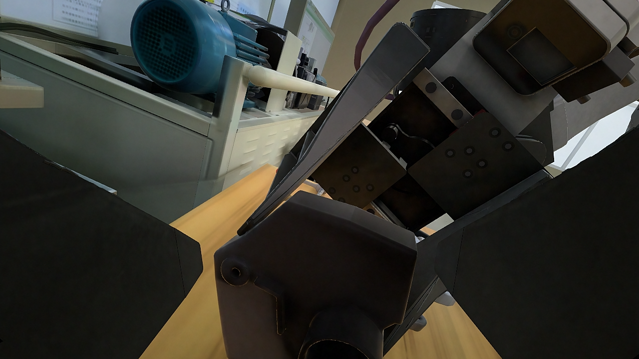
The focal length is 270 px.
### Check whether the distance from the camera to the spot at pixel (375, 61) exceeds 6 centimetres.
yes

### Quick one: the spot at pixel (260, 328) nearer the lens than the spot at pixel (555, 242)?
no

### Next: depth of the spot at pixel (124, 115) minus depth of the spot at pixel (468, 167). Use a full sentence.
Behind the spot at pixel (468, 167), at a greater camera distance, sits the spot at pixel (124, 115), by 51.0 centimetres.

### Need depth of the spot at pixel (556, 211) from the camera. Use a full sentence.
The spot at pixel (556, 211) appears at a camera distance of 5.1 centimetres.

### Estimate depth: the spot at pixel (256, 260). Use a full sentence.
In camera coordinates, the spot at pixel (256, 260) has a depth of 10.5 centimetres.

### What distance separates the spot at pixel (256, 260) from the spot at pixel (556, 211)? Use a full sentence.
The actual distance between the spot at pixel (256, 260) and the spot at pixel (556, 211) is close to 9.2 centimetres.

